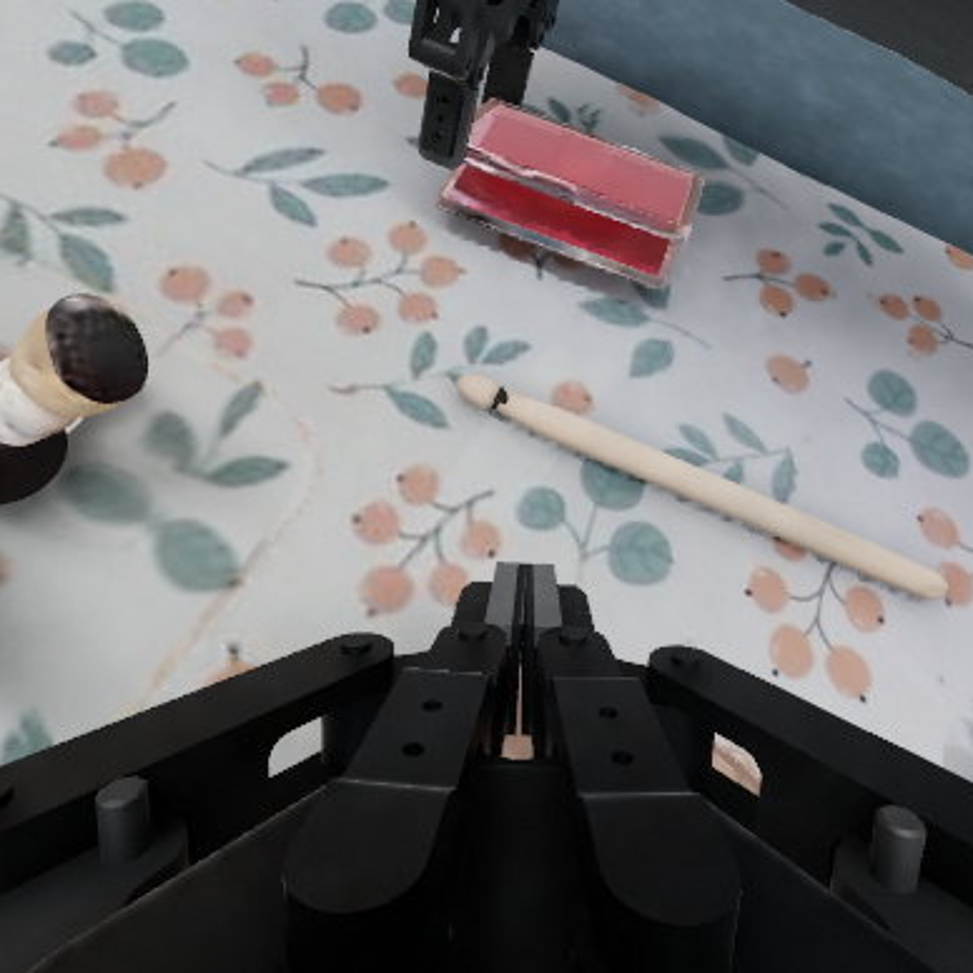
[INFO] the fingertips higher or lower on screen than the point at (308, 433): lower
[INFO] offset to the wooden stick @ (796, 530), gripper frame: 12.1 centimeters to the right, then 2.6 centimeters down, then 15.1 centimeters forward
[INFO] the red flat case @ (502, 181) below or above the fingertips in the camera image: above
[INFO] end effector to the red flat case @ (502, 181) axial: 23.7 centimeters
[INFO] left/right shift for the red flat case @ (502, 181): 1.5 centimeters to the left
